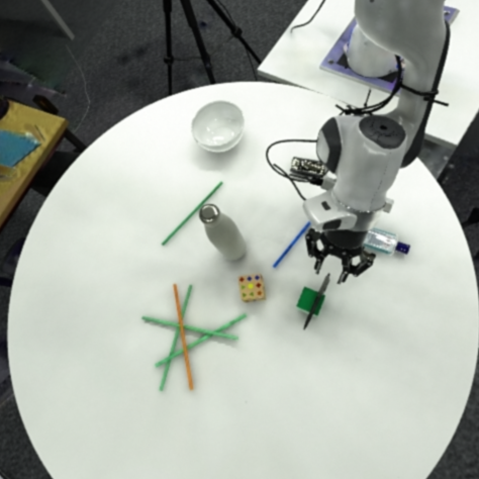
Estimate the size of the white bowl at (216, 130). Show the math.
Physical span ≈ 15.5 cm
Edge pixels: (191, 125), (244, 125)
Span in the image = 244 - 191 = 53 px
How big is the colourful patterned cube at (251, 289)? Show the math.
Physical span ≈ 5.9 cm
Edge pixels: (250, 274), (253, 300)
Span in the image = √((253 - 250)² + (300 - 274)²) = 26 px
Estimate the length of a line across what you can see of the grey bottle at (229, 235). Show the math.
Physical span ≈ 6.5 cm
Edge pixels: (215, 246), (238, 229)
Span in the image = √((238 - 215)² + (246 - 229)²) = 29 px
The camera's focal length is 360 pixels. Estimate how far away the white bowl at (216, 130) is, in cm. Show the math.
Distance = focal length · physical span / span in the image = 360 · 15.5 / 53 = 105.3 cm
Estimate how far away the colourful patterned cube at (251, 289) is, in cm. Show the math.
Distance = focal length · physical span / span in the image = 360 · 5.9 / 26 = 81.7 cm
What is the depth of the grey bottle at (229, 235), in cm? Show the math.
Distance = focal length · physical span / span in the image = 360 · 6.5 / 29 = 80.7 cm
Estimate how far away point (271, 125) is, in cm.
104.0
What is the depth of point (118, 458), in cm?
80.8
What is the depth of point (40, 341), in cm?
96.5
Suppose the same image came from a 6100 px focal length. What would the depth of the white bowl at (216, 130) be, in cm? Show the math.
Distance = focal length · physical span / span in the image = 6100 · 15.5 / 53 = 1784.0 cm
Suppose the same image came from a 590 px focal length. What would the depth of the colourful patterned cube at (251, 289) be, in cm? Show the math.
Distance = focal length · physical span / span in the image = 590 · 5.9 / 26 = 133.9 cm
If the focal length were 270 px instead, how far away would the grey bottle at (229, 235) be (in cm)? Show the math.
Distance = focal length · physical span / span in the image = 270 · 6.5 / 29 = 60.5 cm
